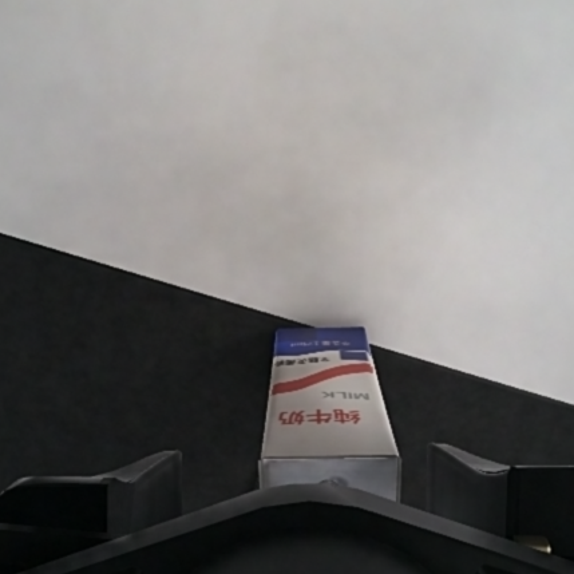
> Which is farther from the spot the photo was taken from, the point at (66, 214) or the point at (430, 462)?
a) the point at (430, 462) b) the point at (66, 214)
b
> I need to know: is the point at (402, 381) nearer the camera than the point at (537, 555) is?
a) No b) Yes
a
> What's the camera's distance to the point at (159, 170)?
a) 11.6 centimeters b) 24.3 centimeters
b
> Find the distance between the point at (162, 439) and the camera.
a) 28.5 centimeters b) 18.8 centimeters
a
